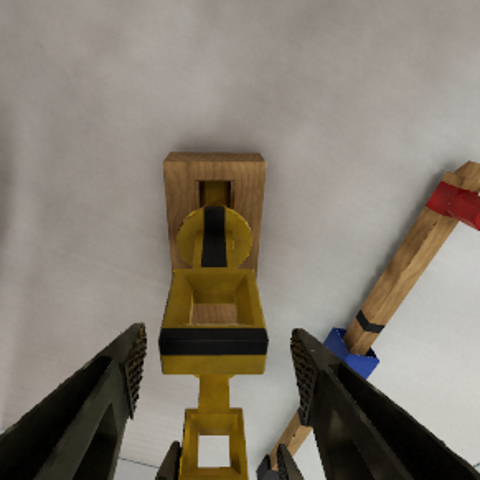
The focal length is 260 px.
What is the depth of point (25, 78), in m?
0.16
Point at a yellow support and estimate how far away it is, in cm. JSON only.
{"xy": [215, 231], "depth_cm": 14.8}
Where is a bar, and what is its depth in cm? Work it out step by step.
Pixel: (373, 314)
Endpoints: (347, 347), (476, 162)
Apparent span = √((476 - 347)² + (347 - 162)²) = 226 px
Physical span ≈ 17.7 cm
Depth = focal length · physical span / apparent span = 260 · 17.7 / 226 = 20.4 cm
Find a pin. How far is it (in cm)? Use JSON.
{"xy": [467, 211], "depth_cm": 16.2}
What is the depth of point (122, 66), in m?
0.16
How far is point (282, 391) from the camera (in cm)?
30.3
